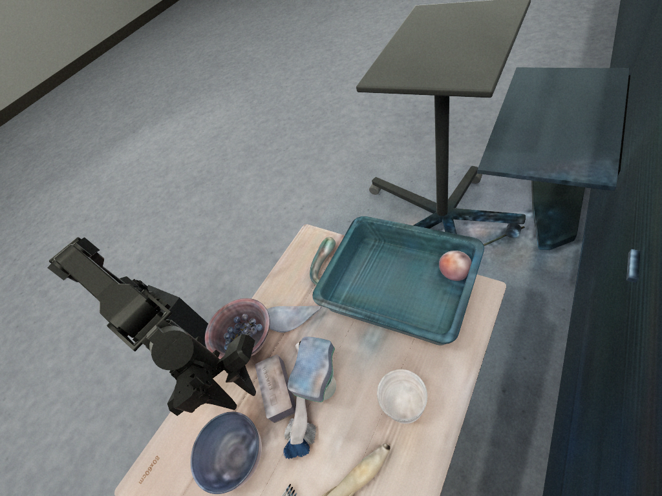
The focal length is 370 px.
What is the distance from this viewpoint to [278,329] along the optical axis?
0.923 metres

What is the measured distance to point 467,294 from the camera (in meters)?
0.788

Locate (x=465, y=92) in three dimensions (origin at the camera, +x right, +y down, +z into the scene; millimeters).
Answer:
(326, -378, 892)

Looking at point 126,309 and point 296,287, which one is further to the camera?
point 296,287

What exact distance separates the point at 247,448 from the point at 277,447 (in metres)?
0.065

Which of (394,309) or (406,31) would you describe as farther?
(406,31)

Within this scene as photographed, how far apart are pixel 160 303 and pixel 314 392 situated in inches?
12.63

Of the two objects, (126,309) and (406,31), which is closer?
(126,309)

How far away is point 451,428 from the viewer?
70.7cm

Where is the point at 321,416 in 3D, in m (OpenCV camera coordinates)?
(-0.020, 0.358, 0.777)

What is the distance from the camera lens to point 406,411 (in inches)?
29.15

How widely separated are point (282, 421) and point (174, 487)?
252mm

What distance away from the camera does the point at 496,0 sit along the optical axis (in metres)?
1.133

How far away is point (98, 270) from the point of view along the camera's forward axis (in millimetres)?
629

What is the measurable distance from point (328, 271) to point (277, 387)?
0.956ft

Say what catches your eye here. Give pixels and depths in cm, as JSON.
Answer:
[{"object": "yellow banana", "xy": [367, 467], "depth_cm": 67.3}, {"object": "green tray", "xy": [374, 270], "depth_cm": 96.4}, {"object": "kitchen sponge", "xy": [305, 379], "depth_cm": 71.1}, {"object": "whitish round container", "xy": [395, 400], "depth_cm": 75.9}, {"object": "grapes", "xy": [245, 328], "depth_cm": 92.7}, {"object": "rectangular block", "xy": [277, 408], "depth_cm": 76.6}]

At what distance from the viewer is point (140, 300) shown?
584 millimetres

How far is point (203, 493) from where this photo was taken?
2.430ft
